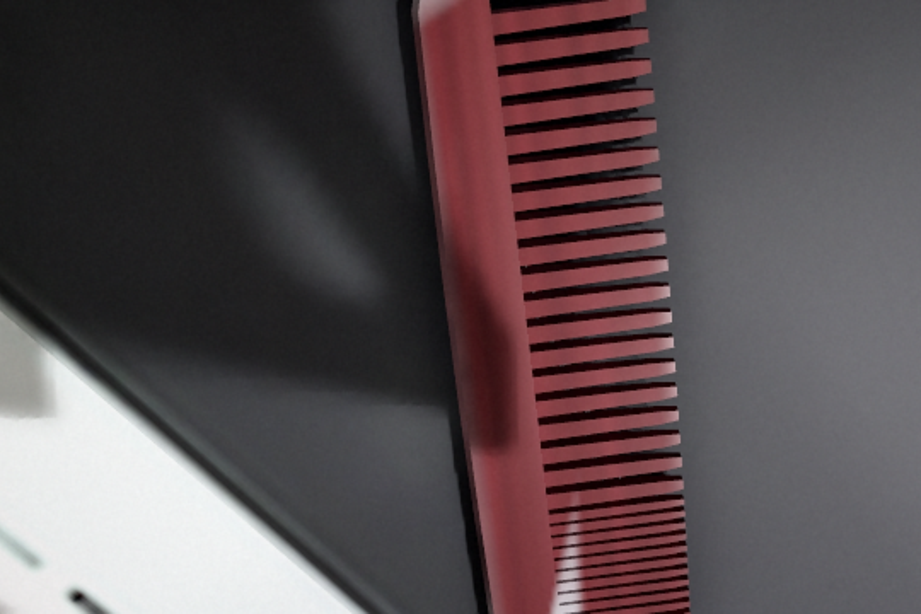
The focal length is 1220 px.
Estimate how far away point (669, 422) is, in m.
0.134
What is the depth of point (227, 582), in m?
0.147
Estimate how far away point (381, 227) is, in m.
0.128
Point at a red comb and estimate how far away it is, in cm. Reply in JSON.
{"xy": [538, 543], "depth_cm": 14.0}
